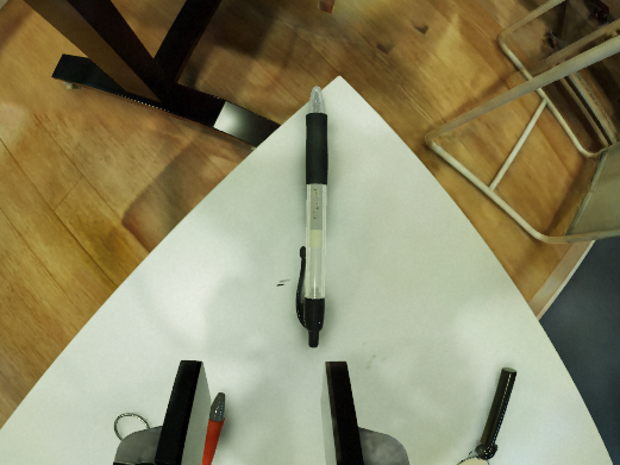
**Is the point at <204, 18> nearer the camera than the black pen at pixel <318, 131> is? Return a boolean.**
False

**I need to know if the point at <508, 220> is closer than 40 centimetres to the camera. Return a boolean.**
False

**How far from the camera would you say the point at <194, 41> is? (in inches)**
About 30.0 inches.

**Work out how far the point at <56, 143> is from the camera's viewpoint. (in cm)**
It's about 86.8 centimetres away.

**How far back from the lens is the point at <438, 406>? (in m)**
Close to 0.216 metres.

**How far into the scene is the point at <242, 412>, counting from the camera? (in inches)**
Around 8.0 inches.

